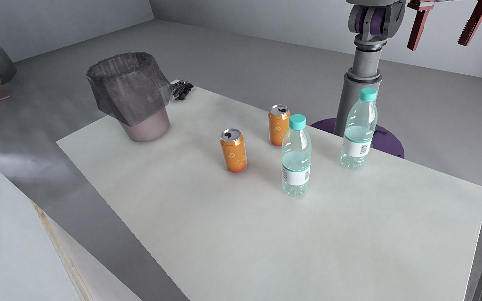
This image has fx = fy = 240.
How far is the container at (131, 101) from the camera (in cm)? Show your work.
Real span: about 22.0 cm
Edge pixels: (97, 105), (159, 68)
Span in pixels = sqrt((159 - 97)^2 + (105 - 68)^2) = 72 px
Depth = focal length * real span / span in pixels = 240 * 22.0 / 72 = 73.3 cm
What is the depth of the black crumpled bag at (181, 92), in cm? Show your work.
Real span: about 8.8 cm
Edge pixels: (181, 100), (183, 81)
Span in pixels = sqrt((183 - 181)^2 + (100 - 81)^2) = 19 px
Depth = focal length * real span / span in pixels = 240 * 8.8 / 19 = 111.2 cm
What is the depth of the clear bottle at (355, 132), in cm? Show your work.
Real span: about 6.3 cm
Edge pixels: (345, 130), (372, 136)
Span in pixels = sqrt((372 - 345)^2 + (136 - 130)^2) = 28 px
Depth = focal length * real span / span in pixels = 240 * 6.3 / 28 = 54.0 cm
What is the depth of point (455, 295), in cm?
41.7
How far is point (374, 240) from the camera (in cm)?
50.4
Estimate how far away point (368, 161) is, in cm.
67.0
